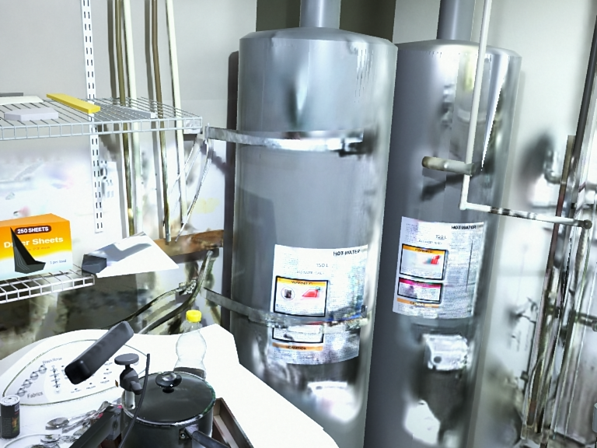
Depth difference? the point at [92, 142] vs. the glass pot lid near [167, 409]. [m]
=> Looks like 0.62 meters.
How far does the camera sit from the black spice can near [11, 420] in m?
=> It's roughly 1.43 meters from the lens.
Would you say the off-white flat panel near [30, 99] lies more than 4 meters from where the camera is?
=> No.
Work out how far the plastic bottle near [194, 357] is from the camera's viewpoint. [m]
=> Close to 1.57 meters.
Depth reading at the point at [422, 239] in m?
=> 2.25 meters or so.
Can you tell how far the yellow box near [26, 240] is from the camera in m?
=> Its depth is about 1.51 meters.
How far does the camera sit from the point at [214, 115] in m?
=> 2.17 meters or so.
